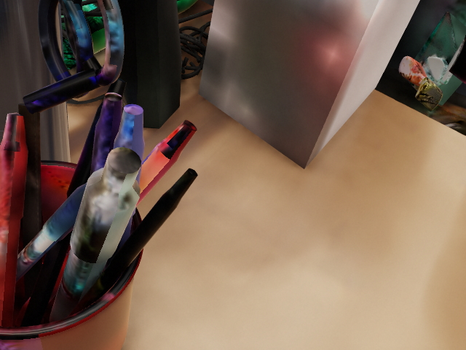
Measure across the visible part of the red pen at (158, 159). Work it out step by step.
Physical span ≈ 1.0 cm
Opposite edges: (150, 152), (169, 169)
Apparent span = √((169 − 150)² + (169 − 152)²) = 25 px
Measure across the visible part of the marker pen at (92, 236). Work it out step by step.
Physical span ≈ 1.7 cm
Opposite edges: (72, 230), (117, 244)
Apparent span = √((117 − 72)² + (244 − 230)²) = 47 px
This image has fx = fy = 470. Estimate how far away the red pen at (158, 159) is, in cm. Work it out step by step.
Distance from the camera = focal length × physical span ÷ apparent span = 470 × 1.0 ÷ 25 = 18.8 cm
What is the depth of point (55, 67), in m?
0.209
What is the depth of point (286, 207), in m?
0.337
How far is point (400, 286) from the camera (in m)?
0.309
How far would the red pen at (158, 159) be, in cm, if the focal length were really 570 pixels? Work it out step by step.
Distance from the camera = focal length × physical span ÷ apparent span = 570 × 1.0 ÷ 25 = 22.8 cm
